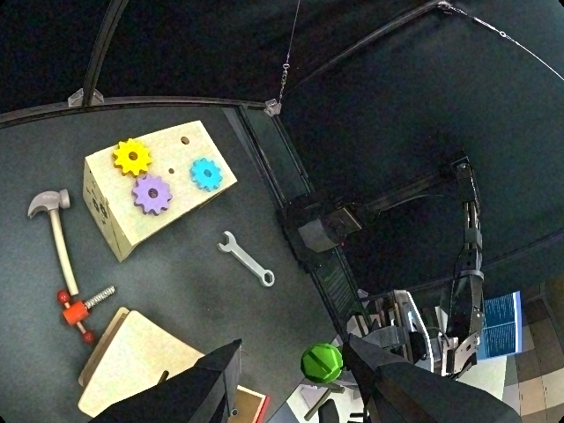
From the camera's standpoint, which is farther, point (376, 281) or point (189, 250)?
point (376, 281)

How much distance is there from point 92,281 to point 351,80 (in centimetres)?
77.5

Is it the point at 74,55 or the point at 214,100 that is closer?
the point at 74,55

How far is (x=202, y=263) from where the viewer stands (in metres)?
0.43

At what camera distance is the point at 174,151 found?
31.8 centimetres

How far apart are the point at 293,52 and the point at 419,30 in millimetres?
373

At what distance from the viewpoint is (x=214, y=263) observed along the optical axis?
1.474 ft

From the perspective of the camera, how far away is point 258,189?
0.62m

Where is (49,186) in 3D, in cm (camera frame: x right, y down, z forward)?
(-37.0, -4.0, 25.3)

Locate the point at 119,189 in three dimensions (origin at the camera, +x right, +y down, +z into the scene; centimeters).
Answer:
(-19.4, -2.6, 24.0)

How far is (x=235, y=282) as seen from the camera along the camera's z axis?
469 millimetres

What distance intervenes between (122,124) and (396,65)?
69.0 cm

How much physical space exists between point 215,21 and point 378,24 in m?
0.47

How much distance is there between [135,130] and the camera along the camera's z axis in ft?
1.32

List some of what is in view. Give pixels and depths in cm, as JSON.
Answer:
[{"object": "yellow toy gear", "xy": [128, 165], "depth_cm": 24.9}, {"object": "hammer", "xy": [37, 204], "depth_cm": 21.5}, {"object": "green toy screw", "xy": [328, 367], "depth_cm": 14.7}]

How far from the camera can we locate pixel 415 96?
0.53m

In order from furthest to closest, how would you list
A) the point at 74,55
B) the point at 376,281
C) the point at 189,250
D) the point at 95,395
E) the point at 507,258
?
the point at 376,281 > the point at 507,258 > the point at 189,250 > the point at 74,55 > the point at 95,395

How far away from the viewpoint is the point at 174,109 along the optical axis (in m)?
0.49
